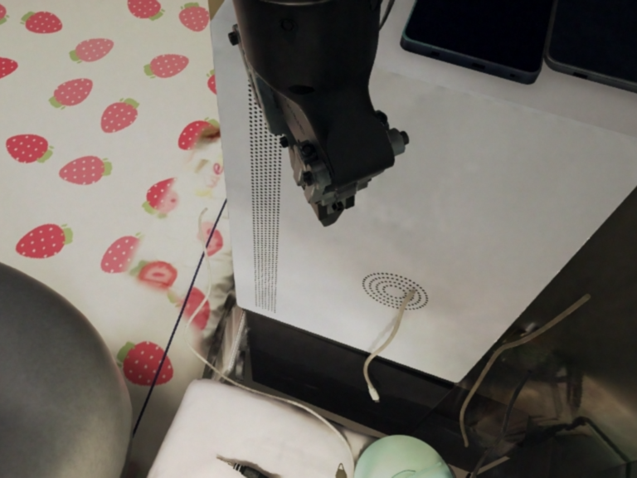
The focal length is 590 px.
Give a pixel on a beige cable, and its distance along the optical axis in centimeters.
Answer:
(527, 338), 57.9 centimeters

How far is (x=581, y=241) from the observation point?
417 millimetres

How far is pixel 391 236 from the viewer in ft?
1.597

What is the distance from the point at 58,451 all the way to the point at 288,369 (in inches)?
14.07

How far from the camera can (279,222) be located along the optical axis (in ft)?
1.730

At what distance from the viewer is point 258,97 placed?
0.860 ft

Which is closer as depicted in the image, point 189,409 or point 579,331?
point 579,331

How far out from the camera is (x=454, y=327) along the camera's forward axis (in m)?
0.579

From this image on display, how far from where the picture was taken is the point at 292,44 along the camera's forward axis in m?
0.182

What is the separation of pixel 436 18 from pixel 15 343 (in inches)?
22.38

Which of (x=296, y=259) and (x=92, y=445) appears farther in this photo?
(x=92, y=445)

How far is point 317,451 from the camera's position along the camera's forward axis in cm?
72.8

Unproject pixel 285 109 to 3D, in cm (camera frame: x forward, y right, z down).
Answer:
(24.7, -1.4, -5.4)

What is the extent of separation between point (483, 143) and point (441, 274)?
0.164m

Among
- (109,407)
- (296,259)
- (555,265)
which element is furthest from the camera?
(109,407)

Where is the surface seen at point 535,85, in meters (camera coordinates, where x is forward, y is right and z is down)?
(0.349, 0.127, -0.090)

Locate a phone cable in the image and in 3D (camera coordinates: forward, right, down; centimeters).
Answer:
(376, 399), at (76.7, 7.4, 20.8)

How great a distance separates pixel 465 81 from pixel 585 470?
0.777 meters

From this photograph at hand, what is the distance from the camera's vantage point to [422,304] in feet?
1.845
